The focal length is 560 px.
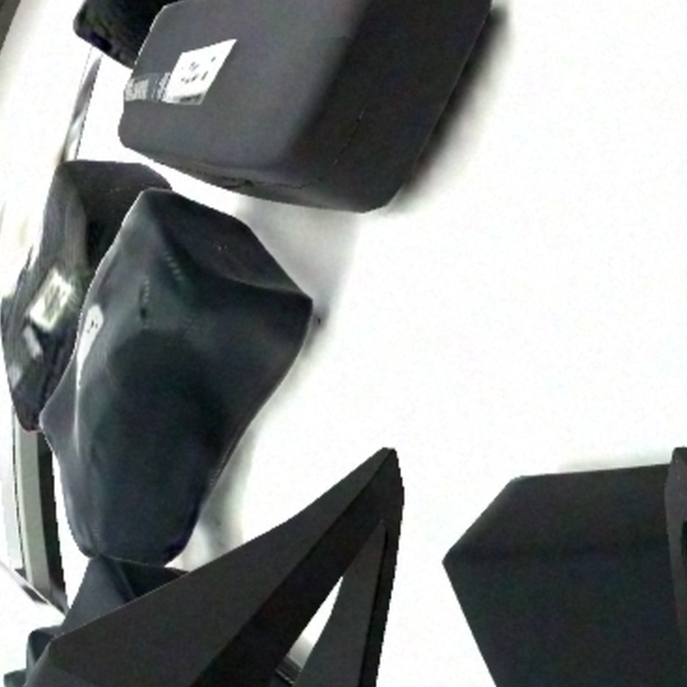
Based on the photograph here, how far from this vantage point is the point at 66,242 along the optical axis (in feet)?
1.55

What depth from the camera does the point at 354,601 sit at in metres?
0.10

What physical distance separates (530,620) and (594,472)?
3.54 inches

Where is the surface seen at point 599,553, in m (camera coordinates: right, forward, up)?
(0.082, 0.168, -0.074)

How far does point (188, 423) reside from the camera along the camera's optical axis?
14.97 inches

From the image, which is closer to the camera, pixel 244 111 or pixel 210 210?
pixel 244 111

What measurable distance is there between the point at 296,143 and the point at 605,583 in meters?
0.24

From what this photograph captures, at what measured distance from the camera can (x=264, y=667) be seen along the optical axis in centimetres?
5.8

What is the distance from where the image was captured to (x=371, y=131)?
289 millimetres

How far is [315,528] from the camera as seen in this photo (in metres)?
0.08

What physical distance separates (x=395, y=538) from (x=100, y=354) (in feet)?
0.95

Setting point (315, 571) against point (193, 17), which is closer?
point (315, 571)

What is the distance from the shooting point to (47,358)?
49.5 centimetres

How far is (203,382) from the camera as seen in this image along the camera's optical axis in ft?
1.18

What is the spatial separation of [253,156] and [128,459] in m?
0.22

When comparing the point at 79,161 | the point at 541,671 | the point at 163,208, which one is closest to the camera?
the point at 541,671

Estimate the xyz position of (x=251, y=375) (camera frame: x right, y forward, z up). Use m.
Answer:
(-0.062, 0.375, -0.021)

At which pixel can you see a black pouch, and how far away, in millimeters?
(152,304), 312 millimeters
